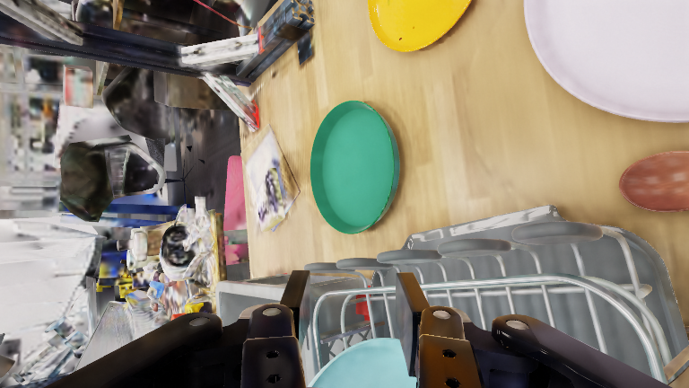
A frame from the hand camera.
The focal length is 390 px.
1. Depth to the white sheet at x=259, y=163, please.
About 787 mm
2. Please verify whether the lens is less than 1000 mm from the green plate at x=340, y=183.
Yes
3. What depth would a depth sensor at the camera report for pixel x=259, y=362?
About 76 mm
